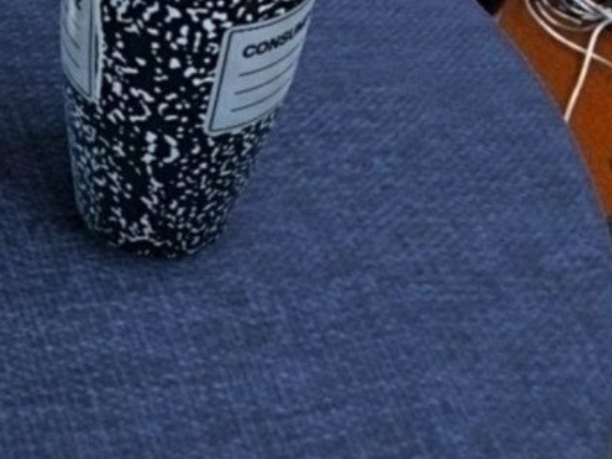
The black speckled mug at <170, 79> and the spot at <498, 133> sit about eight inches from each other.
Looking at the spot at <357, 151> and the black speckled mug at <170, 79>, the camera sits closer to the black speckled mug at <170, 79>.
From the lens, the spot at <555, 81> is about seventy-three inches away.
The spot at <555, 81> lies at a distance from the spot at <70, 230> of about fifty-five inches.
